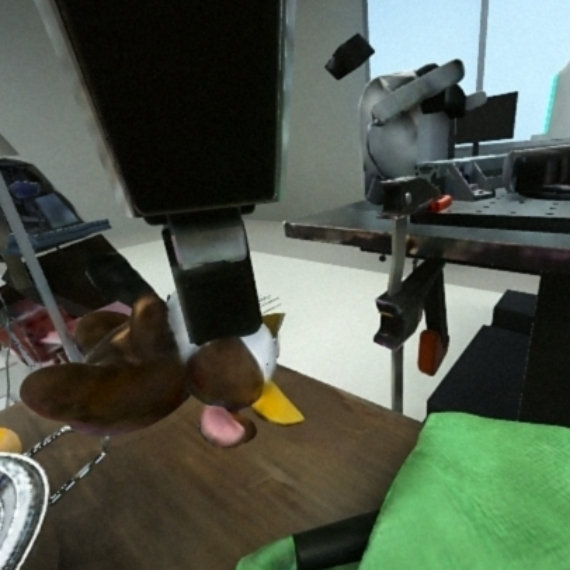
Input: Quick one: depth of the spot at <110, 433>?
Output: 3.9 inches
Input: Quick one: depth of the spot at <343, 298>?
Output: 77.9 inches
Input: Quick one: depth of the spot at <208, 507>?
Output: 5.3 inches
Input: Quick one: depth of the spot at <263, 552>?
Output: 3.3 inches
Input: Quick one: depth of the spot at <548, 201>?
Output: 9.2 inches
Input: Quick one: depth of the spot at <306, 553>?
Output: 3.2 inches
